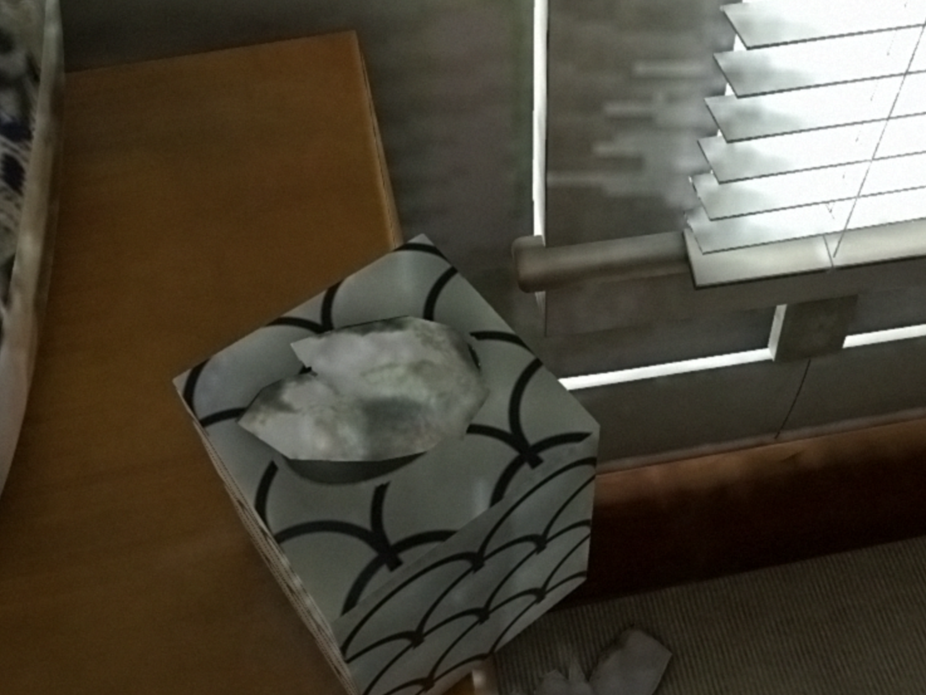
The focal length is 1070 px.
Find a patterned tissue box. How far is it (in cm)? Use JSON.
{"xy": [382, 577], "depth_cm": 33.2}
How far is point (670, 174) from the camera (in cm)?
85.4
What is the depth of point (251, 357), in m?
0.385
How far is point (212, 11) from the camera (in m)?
0.734
